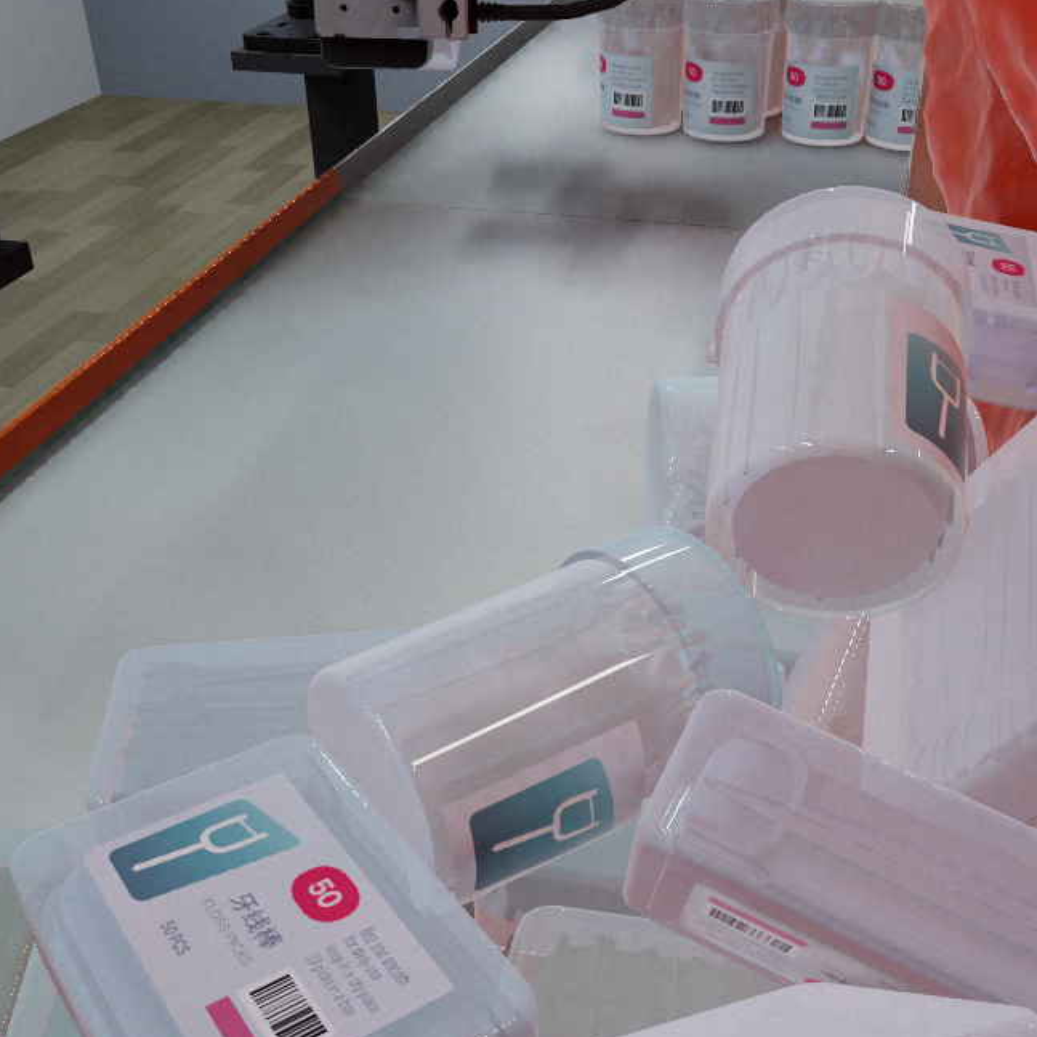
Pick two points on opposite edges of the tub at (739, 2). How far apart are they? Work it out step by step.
Real size ≈ 5.2 cm
Edges: (684, 9), (778, 9)
Apparent size = 778 - 684 = 94 px
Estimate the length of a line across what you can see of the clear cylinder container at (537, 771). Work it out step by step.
Real size ≈ 4.8 cm
Edges: (458, 611), (574, 850)
Apparent size = √((574 - 458)² + (850 - 611)²) = 266 px
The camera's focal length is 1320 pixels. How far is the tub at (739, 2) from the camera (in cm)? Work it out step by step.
Depth = focal length · real size / apparent size = 1320 · 5.2 / 94 = 73.0 cm
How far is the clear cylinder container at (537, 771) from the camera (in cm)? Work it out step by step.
Depth = focal length · real size / apparent size = 1320 · 4.8 / 266 = 23.8 cm
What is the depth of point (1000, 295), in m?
0.360
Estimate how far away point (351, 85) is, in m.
1.012
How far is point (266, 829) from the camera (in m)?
0.222
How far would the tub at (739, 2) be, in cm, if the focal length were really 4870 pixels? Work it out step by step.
Depth = focal length · real size / apparent size = 4870 · 5.2 / 94 = 269.4 cm
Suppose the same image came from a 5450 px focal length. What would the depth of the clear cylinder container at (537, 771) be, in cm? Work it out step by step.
Depth = focal length · real size / apparent size = 5450 · 4.8 / 266 = 98.3 cm
